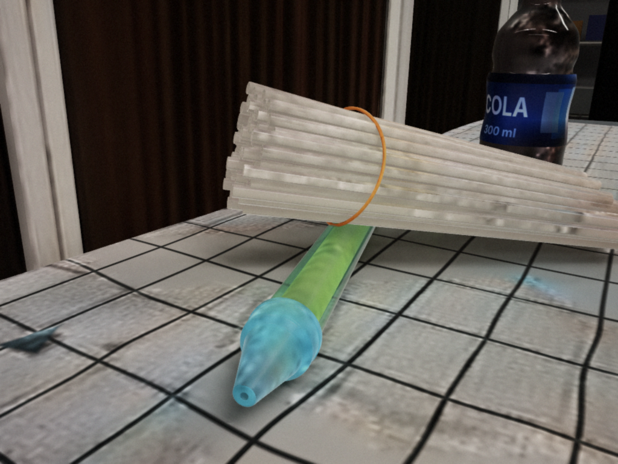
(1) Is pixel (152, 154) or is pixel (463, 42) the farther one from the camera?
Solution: pixel (463, 42)
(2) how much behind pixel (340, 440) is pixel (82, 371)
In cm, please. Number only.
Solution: 3.1
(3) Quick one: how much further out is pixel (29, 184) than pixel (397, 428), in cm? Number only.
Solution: 13.1
